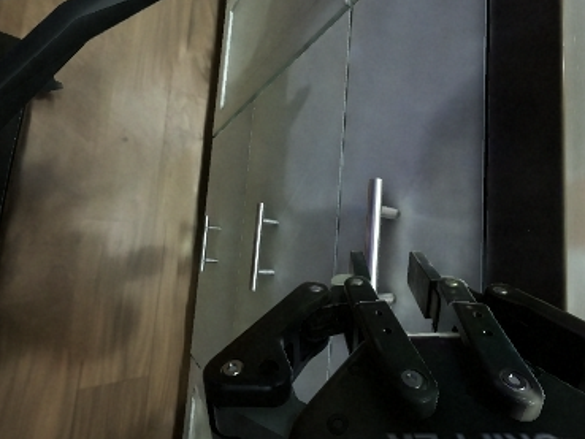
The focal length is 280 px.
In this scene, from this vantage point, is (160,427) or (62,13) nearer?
(62,13)

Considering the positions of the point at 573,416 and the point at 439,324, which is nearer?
the point at 573,416

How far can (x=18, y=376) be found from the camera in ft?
2.450

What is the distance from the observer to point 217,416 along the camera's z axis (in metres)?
0.077

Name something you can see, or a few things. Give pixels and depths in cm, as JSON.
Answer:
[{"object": "cabinet door", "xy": [294, 11], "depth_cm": 49.5}]

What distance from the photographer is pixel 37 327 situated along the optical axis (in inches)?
30.21

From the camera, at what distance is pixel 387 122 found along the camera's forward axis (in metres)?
0.265

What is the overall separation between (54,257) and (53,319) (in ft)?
0.496

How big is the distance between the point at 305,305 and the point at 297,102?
0.390 meters

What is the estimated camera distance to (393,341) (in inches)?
2.94

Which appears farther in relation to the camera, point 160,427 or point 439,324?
point 160,427

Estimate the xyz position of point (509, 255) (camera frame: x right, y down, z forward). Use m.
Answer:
(0.136, 0.023, 0.150)

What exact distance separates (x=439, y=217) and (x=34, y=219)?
0.920 m

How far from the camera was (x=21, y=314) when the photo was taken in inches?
29.79

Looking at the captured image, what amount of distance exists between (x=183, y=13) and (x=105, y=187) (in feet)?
1.985

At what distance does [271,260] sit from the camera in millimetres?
443

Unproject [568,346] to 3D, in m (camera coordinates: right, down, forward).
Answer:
(0.093, 0.043, 0.078)

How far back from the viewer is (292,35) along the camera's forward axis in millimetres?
474
